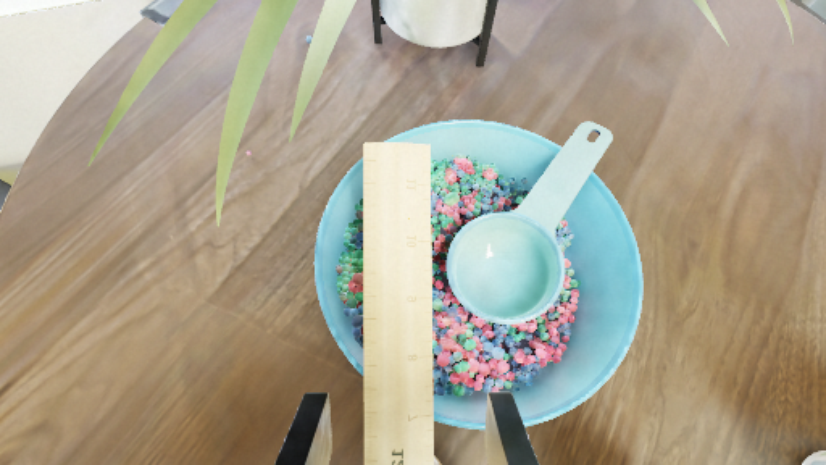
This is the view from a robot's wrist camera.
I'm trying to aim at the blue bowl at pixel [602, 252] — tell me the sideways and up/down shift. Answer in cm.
11.2 cm right / 1.6 cm up.
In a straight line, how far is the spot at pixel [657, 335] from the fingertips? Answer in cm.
~21.4 cm.
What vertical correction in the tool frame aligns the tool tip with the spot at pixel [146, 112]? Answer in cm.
10.0 cm up.
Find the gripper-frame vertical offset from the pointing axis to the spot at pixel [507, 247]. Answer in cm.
1.7 cm up.
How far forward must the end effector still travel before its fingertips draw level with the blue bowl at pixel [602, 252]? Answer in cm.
~11.6 cm.
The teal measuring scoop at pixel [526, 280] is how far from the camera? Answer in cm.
~23.2 cm.
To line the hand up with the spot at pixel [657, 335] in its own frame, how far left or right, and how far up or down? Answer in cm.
16.3 cm right / 4.6 cm down.
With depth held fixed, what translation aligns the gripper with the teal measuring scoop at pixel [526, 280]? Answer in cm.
6.8 cm right / 0.0 cm up.
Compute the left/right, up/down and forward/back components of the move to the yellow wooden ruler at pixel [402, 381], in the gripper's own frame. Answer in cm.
0.3 cm left / 2.0 cm down / 4.4 cm forward.
